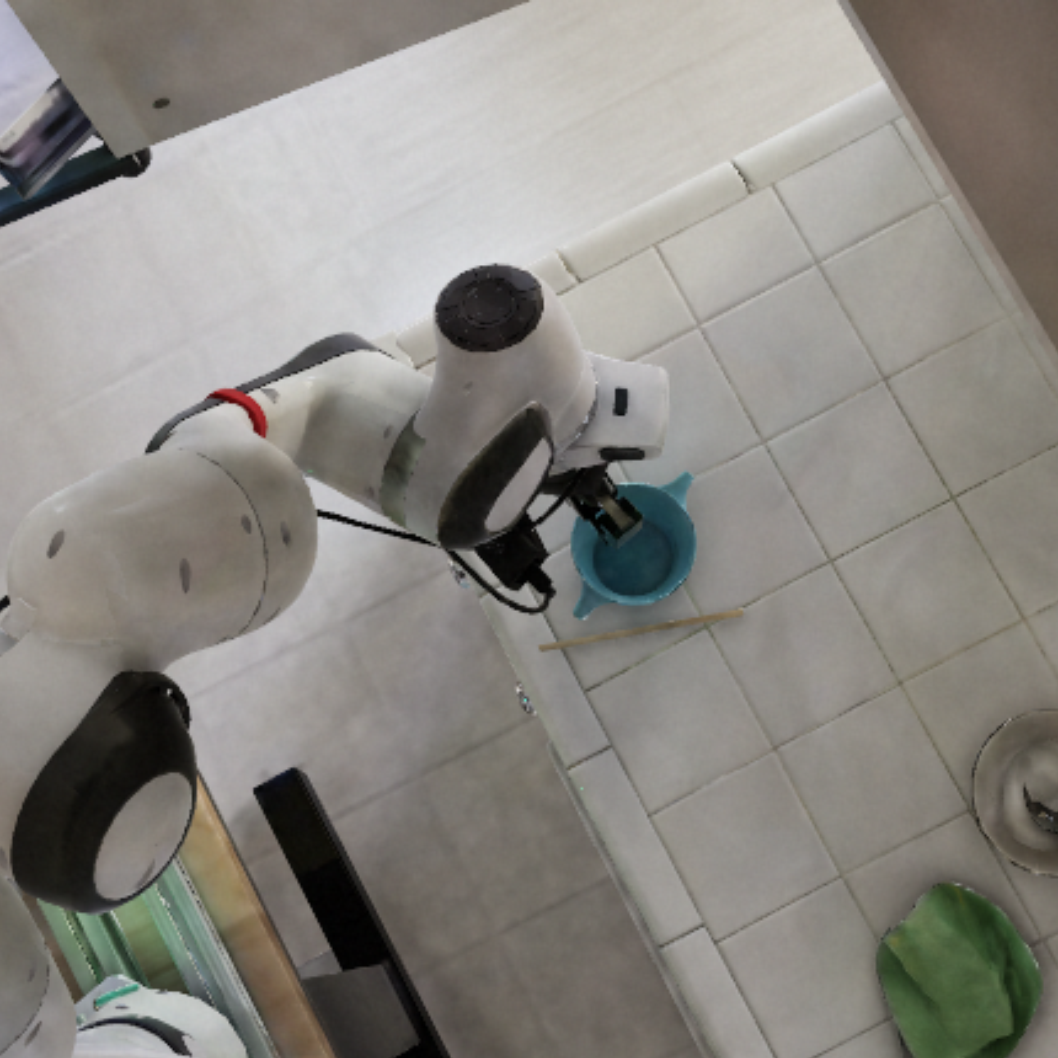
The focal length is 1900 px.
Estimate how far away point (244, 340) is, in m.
2.560
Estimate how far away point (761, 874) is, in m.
1.494
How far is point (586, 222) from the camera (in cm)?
254.2
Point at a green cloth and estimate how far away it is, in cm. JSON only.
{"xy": [992, 992], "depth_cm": 144.2}
